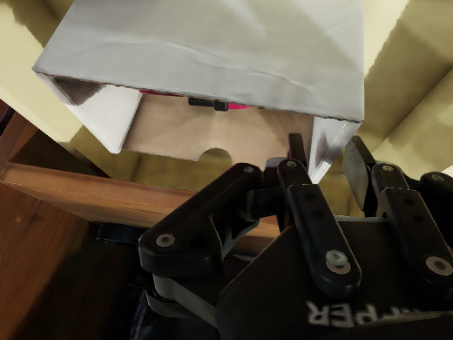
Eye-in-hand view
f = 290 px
Question: how much do we translate the arm in the plane normal to the approach direction to target the spot at 236,112
I need it in centimetres. Count right and down as positive.
Answer: -5.5, -0.5

Question: The spot at 236,112: how far in front of the fingers, along the direction the hand points? I need it in centimetres.
Answer: 5.2

Question: What about the spot at 98,319, within 90 centimeters of the jaw tips? Return a boolean.
Answer: True

